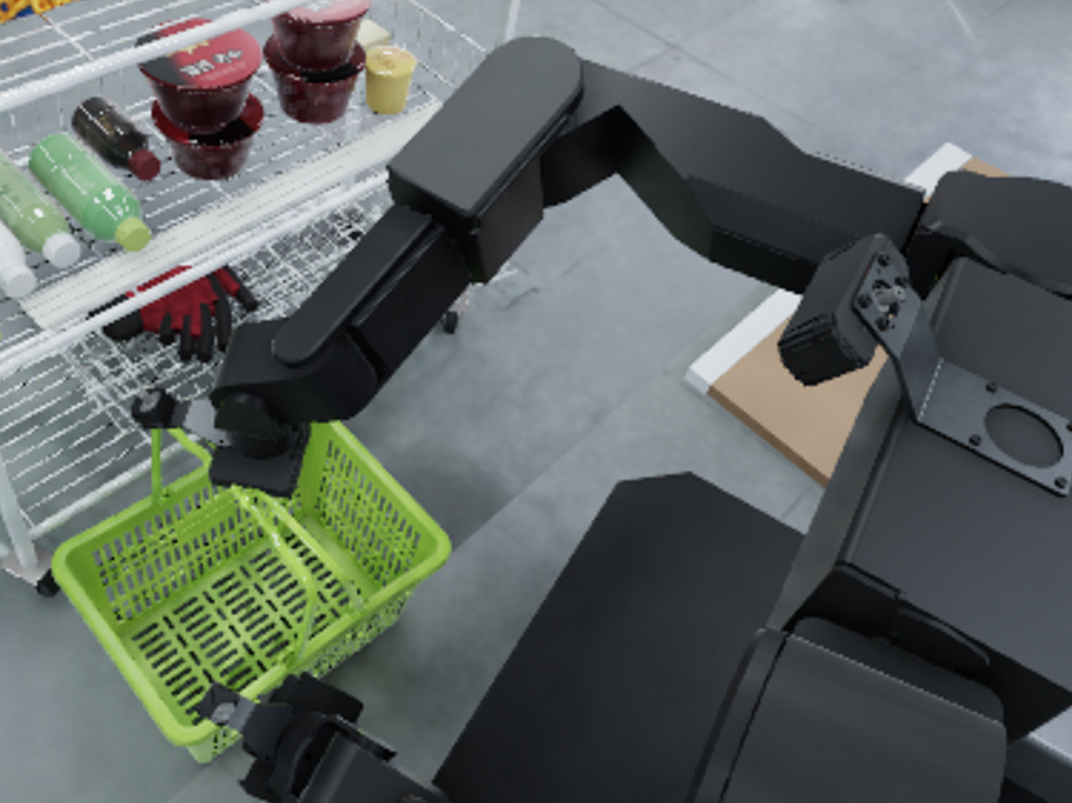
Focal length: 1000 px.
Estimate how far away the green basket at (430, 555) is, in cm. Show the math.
Actual span ≈ 34.3 cm
Edge pixels: (106, 651), (368, 454)
Apparent span = √((368 − 106)² + (651 − 454)²) = 328 px
Distance = focal length × actual span / apparent span = 1000 × 34.3 / 328 = 104.6 cm
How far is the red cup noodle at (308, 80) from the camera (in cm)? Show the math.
Actual span ≈ 9.6 cm
Edge pixels: (272, 78), (354, 84)
Apparent span = √((354 − 272)² + (84 − 78)²) = 82 px
Distance = focal length × actual span / apparent span = 1000 × 9.6 / 82 = 117.1 cm
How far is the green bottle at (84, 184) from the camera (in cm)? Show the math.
Actual span ≈ 5.9 cm
Edge pixels: (63, 206), (104, 165)
Apparent span = √((104 − 63)² + (206 − 165)²) = 58 px
Distance = focal length × actual span / apparent span = 1000 × 5.9 / 58 = 101.7 cm
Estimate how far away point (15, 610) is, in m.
1.157
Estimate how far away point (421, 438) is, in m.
1.393
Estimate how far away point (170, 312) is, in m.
1.286
